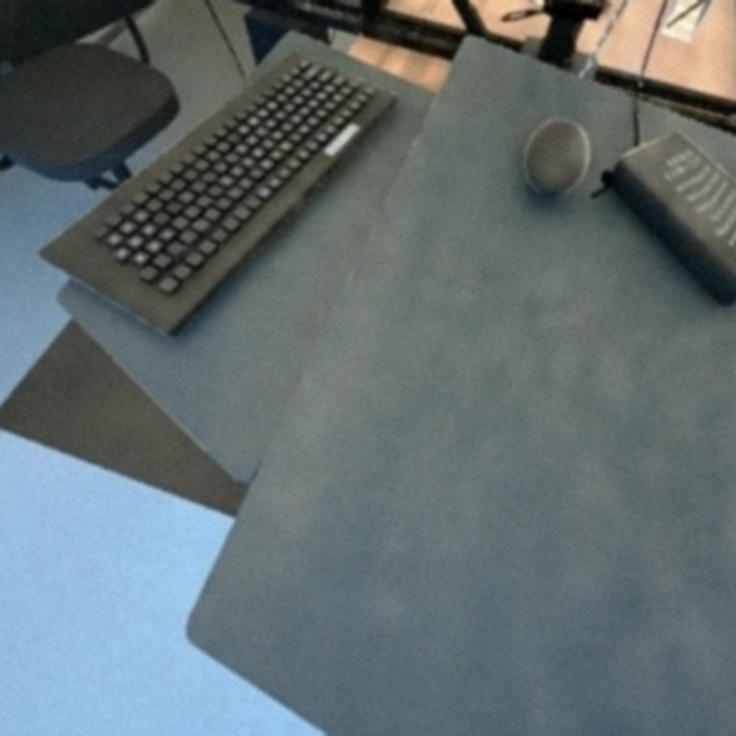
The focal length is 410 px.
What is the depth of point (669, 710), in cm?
25.1
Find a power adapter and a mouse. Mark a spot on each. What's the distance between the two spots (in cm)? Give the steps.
Power adapter: at (730, 260), depth ≈ 36.3 cm
Mouse: at (553, 156), depth ≈ 39.9 cm
Gap across the image ≈ 18.3 cm
Depth gap = 39.9 - 36.3 = 3.6 cm
Distance = √(gap across the image² + depth gap²) = √(18.3² + 3.6²) = 18.7 cm
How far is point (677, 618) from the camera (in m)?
0.272
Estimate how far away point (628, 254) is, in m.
0.400
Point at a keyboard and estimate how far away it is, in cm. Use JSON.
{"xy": [166, 219], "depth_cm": 45.5}
